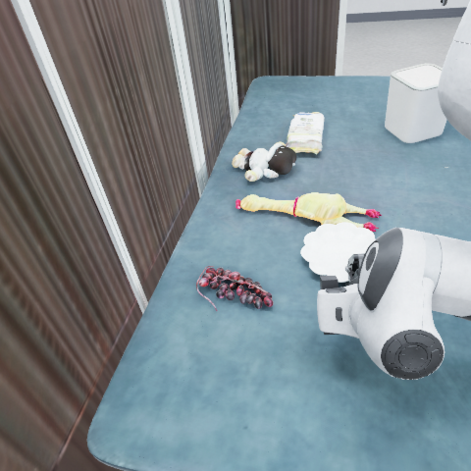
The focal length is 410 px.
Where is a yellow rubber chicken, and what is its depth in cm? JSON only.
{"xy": [330, 213], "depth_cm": 91.6}
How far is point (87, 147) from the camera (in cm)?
82.0
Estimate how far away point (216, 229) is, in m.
0.985
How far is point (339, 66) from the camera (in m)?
1.809
